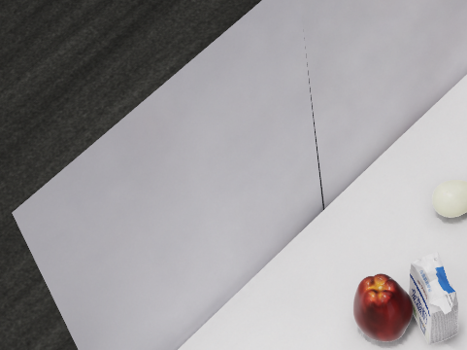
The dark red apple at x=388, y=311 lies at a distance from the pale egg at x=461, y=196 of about 0.20 m.
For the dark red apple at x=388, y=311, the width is 0.08 m.
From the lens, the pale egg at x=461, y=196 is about 1.84 m away.
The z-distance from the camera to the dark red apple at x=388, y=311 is 1.74 m.
